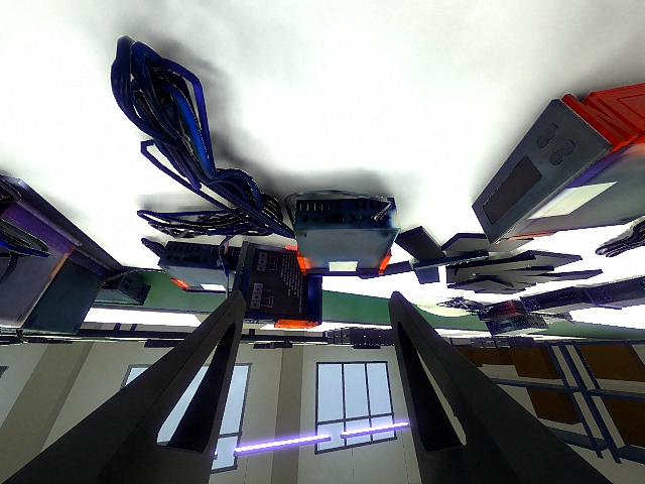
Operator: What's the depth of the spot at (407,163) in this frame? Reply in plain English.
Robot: Looking through the camera, the spot at (407,163) is about 4.8 inches away.
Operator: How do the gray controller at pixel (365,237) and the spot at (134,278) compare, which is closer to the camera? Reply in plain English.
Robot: In this photo, of the gray controller at pixel (365,237) and the spot at (134,278), the one closer to the camera is the gray controller at pixel (365,237).
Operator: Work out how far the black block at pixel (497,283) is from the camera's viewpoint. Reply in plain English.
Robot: The black block at pixel (497,283) sits 11.4 inches from the camera.
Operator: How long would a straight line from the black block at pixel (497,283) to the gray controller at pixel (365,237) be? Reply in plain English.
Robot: Measured point to point, the black block at pixel (497,283) and the gray controller at pixel (365,237) are 10.7 inches apart.
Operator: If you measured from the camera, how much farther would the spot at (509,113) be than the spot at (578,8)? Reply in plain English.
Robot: The range offset of the spot at (509,113) beyond the spot at (578,8) is 1.1 inches.
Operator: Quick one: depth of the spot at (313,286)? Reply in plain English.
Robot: The spot at (313,286) appears at a camera distance of 8.0 inches.
